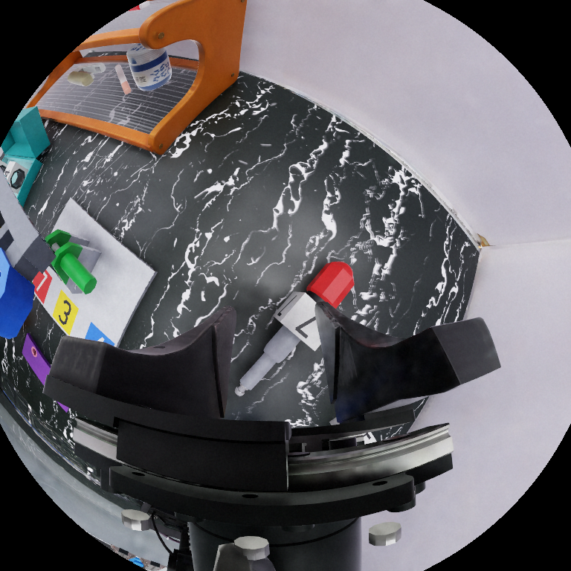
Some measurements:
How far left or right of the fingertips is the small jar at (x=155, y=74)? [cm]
The TCP must translate sideways to align with the small jar at (x=155, y=74), by 16.0 cm to the left.
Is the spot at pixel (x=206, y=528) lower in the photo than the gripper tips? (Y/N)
Y.
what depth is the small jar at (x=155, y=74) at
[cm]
The small jar at (x=155, y=74) has a depth from the camera of 15.7 cm.
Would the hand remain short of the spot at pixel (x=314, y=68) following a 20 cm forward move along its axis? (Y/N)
Y
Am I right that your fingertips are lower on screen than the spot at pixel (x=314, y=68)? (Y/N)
Y.
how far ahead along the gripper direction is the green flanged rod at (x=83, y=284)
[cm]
The forward offset of the green flanged rod at (x=83, y=284) from the gripper's fingertips along the tool axis is 1.2 cm.
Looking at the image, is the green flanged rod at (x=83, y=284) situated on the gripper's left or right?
To grasp the green flanged rod at (x=83, y=284), the jaws have to slide left.
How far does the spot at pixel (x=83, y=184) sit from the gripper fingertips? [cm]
Straight-line range from the fingertips to the spot at pixel (x=83, y=184): 32.1 cm.
